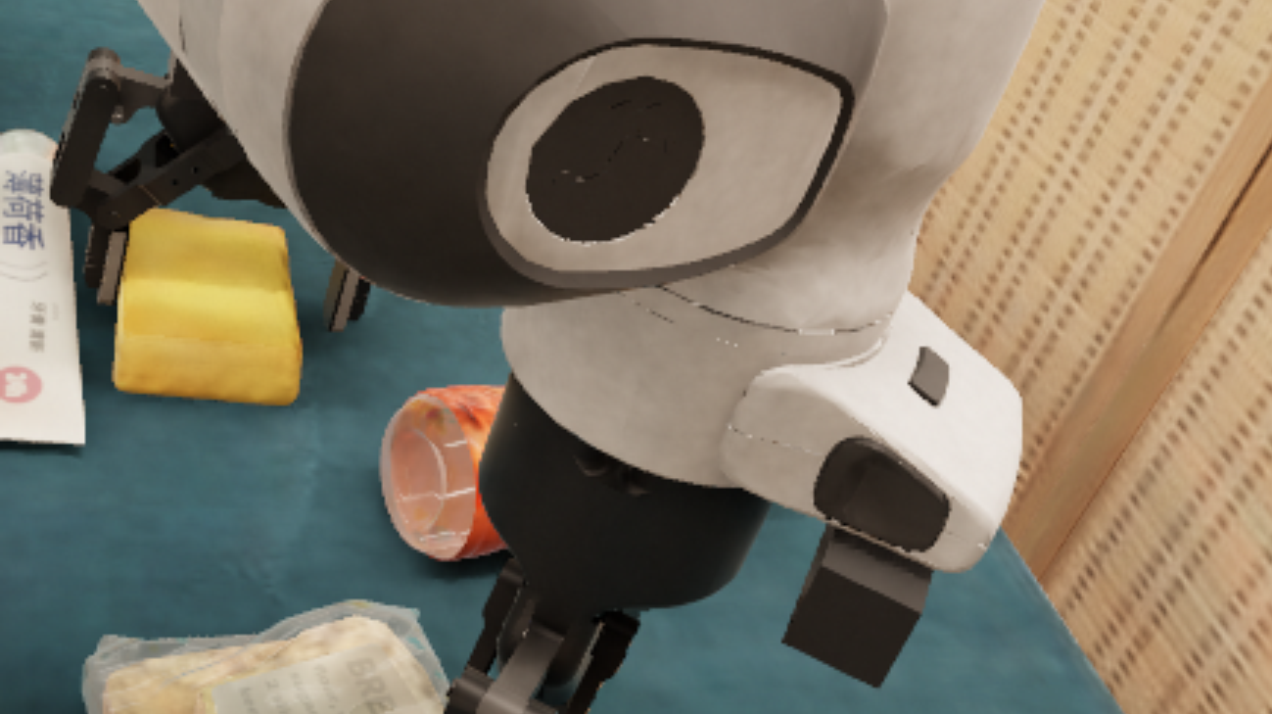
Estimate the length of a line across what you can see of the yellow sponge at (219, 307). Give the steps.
Actual span ≈ 7.0 cm
Edge pixels: (118, 298), (296, 314)
Span in pixels = sqrt((296 - 118)^2 + (314 - 298)^2) = 179 px
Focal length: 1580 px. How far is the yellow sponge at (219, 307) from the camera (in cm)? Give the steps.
Depth = focal length * actual span / span in pixels = 1580 * 7.0 / 179 = 61.8 cm
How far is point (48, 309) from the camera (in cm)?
62.3
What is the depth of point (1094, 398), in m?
1.005
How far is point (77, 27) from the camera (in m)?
0.851
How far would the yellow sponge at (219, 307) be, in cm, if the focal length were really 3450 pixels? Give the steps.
Depth = focal length * actual span / span in pixels = 3450 * 7.0 / 179 = 134.9 cm
